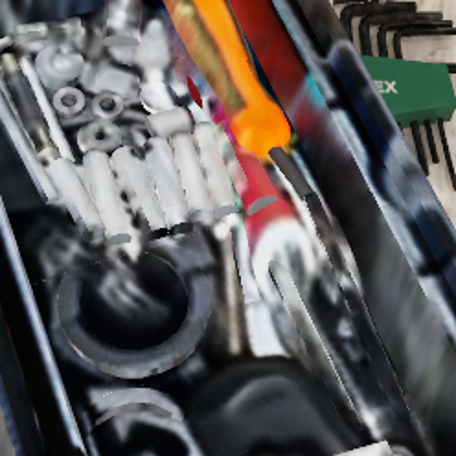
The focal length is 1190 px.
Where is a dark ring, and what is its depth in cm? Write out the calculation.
Position in the image: (118, 339)
Edge pixels: (141, 250), (181, 371)
Span in pixels = √((181 − 141)² + (371 − 250)²) = 127 px
True span ≈ 3.6 cm
Distance = focal length × true span / span in pixels = 1190 × 3.6 / 127 = 33.7 cm
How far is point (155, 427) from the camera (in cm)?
31.3
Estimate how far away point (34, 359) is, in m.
0.275
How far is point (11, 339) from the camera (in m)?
0.276
